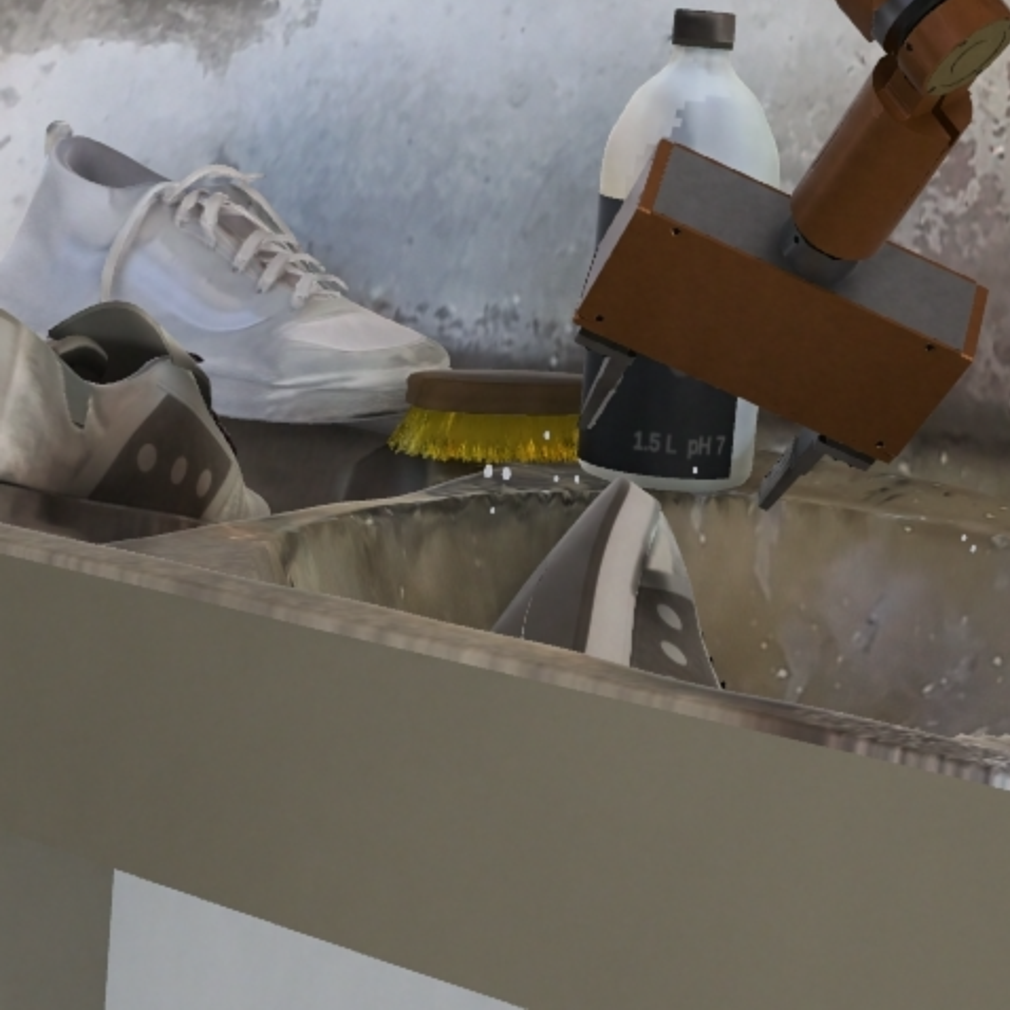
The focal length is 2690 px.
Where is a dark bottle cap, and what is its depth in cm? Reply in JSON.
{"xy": [717, 28], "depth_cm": 137.5}
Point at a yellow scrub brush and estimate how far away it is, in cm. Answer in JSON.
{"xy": [487, 423], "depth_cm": 143.1}
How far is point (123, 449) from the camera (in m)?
1.195
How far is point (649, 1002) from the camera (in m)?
0.922
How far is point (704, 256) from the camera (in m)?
1.115
